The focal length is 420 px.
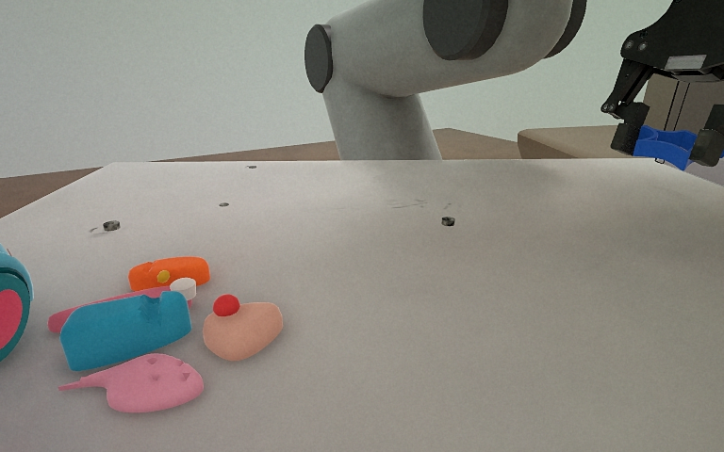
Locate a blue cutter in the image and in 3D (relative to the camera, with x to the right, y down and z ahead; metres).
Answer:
(665, 146), at (0.190, -0.050, 0.266)

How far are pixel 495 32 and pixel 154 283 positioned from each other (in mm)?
385

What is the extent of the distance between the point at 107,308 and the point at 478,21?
395 millimetres

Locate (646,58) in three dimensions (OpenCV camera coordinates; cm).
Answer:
(18.7, -11.0, 27.9)

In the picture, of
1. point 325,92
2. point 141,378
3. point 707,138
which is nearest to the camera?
point 141,378

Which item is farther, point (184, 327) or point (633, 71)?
point (633, 71)

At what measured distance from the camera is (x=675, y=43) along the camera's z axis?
0.265 metres

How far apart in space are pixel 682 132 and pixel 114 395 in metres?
0.345

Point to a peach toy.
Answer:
[243,323]

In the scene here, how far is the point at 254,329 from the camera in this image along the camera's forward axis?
0.616 feet

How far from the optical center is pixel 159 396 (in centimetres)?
15.9

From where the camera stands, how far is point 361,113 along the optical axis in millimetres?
674

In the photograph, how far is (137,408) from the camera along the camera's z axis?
15.8 centimetres

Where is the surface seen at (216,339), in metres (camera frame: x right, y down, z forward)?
(-0.064, 0.050, 0.186)

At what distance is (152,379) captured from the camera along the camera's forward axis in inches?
6.66

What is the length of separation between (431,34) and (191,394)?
441 millimetres

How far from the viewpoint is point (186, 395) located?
0.533 ft

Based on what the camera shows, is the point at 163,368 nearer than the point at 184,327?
Yes

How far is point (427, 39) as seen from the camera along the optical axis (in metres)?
0.481
